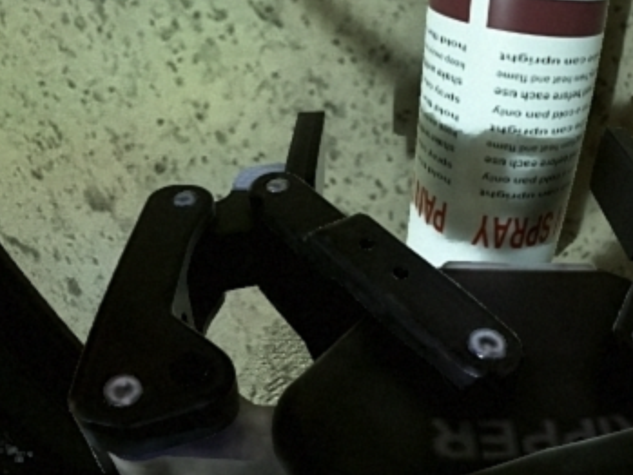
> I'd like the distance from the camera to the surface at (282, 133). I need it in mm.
208 mm
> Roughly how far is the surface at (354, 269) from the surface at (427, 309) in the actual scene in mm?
14 mm
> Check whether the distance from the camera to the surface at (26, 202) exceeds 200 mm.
yes
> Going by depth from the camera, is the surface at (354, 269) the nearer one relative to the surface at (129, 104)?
yes
